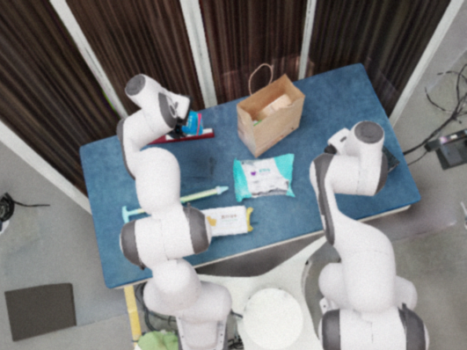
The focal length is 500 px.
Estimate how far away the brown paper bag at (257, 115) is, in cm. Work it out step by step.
Real size ≈ 27.8 cm
Endpoints: (238, 133), (292, 83)
Size in the image = √((292 - 238)² + (133 - 83)²) = 74 px
Distance = focal length × real size / size in the image = 500 × 27.8 / 74 = 187.8 cm
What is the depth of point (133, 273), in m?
1.854
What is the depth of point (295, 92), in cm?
178.6
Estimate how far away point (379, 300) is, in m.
1.010
